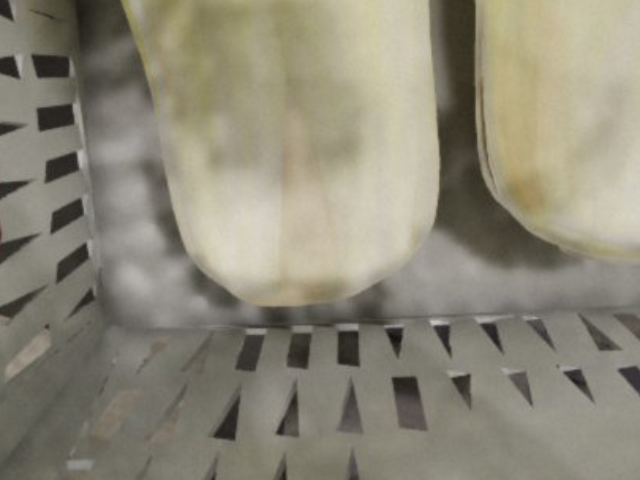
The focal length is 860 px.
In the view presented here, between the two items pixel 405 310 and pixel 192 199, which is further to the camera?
pixel 405 310

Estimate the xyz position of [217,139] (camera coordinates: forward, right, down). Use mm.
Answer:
(205, -25, -24)

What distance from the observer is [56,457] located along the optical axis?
0.203 meters

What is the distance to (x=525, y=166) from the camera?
0.716 feet

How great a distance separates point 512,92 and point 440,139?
0.068 m

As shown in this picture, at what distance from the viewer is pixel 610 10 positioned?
7.66 inches

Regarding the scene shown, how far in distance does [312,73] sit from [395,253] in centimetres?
5.0

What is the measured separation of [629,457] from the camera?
19.3 cm

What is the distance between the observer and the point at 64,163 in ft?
1.802

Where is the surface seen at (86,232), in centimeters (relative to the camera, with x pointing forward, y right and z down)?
(27.1, -7.5, -0.2)

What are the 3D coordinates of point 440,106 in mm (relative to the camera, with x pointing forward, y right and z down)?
(278, 39, -43)

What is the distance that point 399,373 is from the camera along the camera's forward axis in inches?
9.66

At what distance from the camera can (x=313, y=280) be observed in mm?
215

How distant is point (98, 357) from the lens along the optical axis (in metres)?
0.262

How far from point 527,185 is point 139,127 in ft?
0.414

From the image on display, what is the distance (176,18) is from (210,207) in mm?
46

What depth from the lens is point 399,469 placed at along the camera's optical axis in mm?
192

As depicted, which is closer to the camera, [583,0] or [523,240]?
[583,0]

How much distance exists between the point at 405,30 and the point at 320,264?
0.197 ft

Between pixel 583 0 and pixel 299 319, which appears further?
pixel 299 319

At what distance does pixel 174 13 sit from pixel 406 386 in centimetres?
75.1
